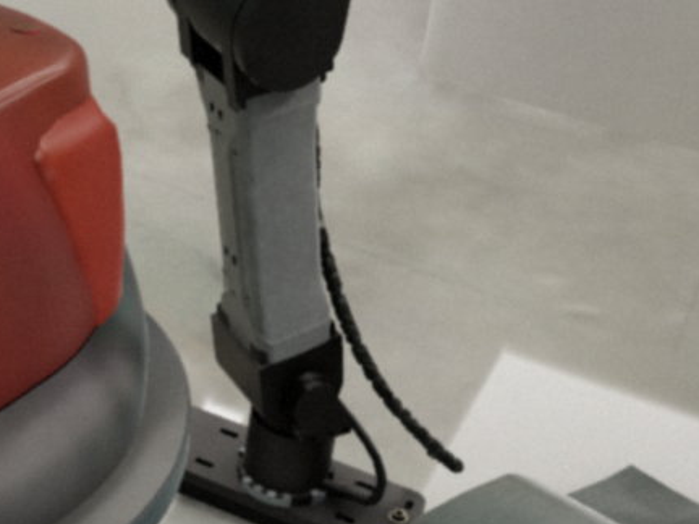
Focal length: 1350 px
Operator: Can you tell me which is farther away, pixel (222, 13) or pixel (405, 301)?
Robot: pixel (405, 301)
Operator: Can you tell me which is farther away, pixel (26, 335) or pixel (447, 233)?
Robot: pixel (447, 233)
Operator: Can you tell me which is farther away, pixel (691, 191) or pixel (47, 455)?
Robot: pixel (691, 191)
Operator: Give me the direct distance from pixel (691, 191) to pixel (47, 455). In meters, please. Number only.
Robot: 1.23
